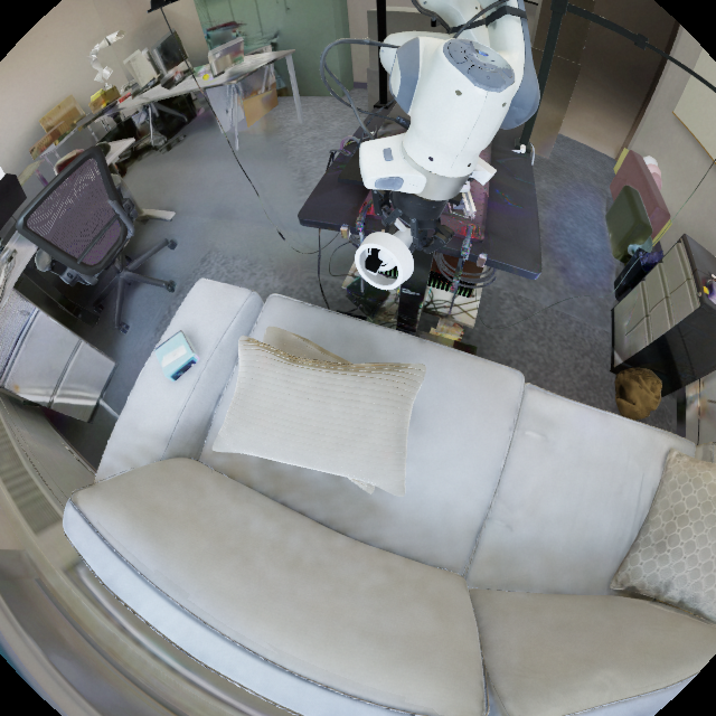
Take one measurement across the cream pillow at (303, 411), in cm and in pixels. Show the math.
True span ≈ 37.0 cm
Edges: (232, 399), (408, 429)
Span in pixels = √((408 - 232)² + (429 - 399)²) = 179 px
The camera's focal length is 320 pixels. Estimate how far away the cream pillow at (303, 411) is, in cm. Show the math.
Depth = focal length · true span / span in pixels = 320 · 37.0 / 179 = 66.1 cm
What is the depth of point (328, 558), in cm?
58.9
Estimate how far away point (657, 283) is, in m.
0.98
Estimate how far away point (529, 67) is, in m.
0.22
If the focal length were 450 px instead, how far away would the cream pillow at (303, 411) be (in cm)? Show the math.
Depth = focal length · true span / span in pixels = 450 · 37.0 / 179 = 93.0 cm
